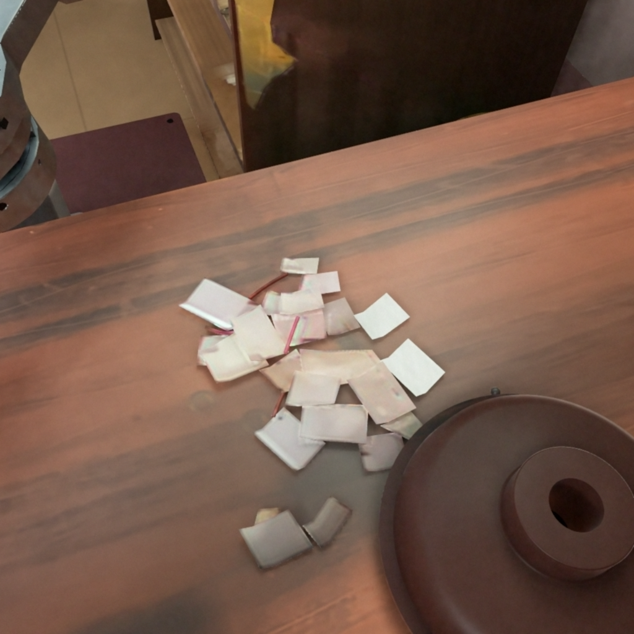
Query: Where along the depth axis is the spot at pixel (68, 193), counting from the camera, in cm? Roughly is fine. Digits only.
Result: 105
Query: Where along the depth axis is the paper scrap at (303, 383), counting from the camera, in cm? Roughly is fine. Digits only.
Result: 34
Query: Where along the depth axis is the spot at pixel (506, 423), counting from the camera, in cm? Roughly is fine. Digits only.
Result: 29
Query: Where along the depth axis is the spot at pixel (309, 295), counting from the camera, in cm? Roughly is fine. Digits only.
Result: 37
